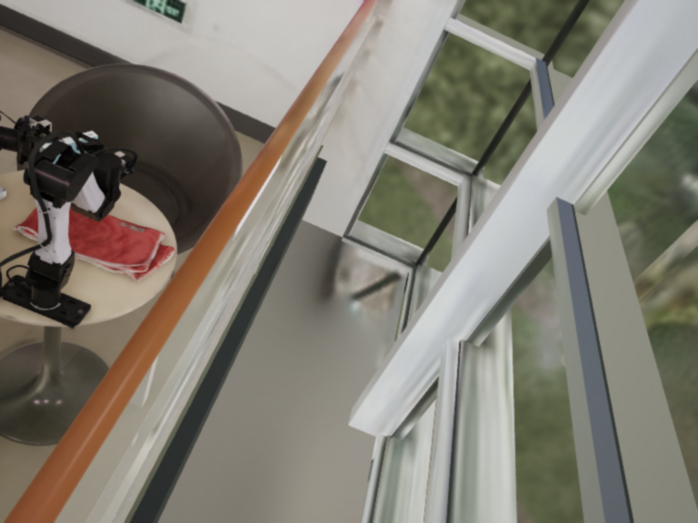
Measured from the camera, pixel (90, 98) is 2.3 metres away.
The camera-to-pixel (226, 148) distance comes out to 2.3 metres.
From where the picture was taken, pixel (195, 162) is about 2.4 metres away.
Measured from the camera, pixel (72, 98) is 2.2 metres away.
